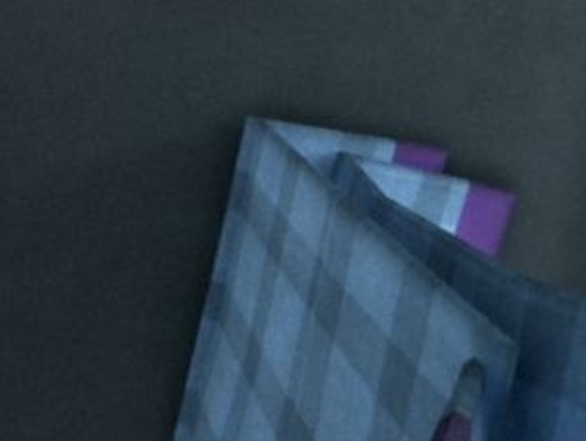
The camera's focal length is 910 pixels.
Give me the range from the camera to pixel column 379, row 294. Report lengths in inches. 7.9 in
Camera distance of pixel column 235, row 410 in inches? 11.3 in
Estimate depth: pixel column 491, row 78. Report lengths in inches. 13.4 in
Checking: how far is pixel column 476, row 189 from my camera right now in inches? 13.5 in
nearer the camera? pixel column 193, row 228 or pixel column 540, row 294 Pixel column 540, row 294
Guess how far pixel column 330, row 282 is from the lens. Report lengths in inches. 9.0 in
